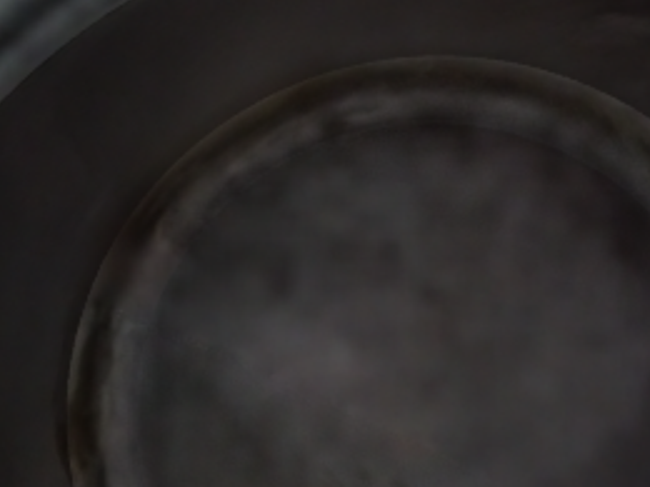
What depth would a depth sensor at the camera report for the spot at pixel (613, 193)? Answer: Depth: 15.6 cm.
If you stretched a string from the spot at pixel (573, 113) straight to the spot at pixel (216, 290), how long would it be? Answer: I get 7.1 cm.
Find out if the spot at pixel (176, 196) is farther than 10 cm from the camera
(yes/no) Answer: yes
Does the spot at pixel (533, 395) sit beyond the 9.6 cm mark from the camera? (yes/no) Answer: yes
